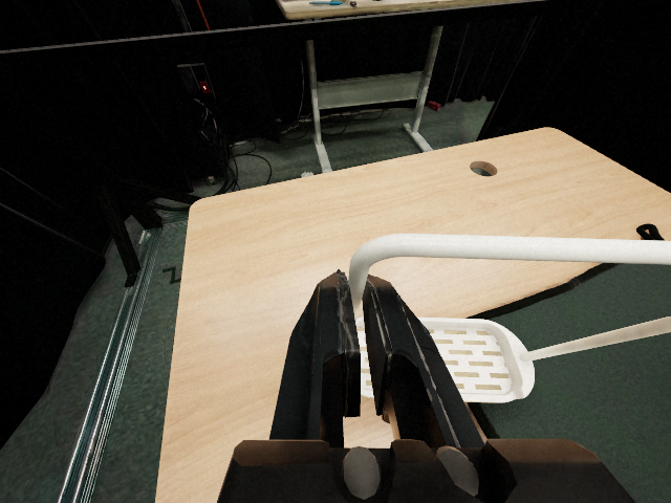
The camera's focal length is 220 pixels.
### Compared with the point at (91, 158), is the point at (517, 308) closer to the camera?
Yes

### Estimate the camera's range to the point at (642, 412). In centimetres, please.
20.1

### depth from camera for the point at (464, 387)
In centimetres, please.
18.4

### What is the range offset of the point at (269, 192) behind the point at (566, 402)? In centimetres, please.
18.8

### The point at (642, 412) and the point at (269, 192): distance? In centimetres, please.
51.8

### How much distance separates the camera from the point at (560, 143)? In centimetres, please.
45.9

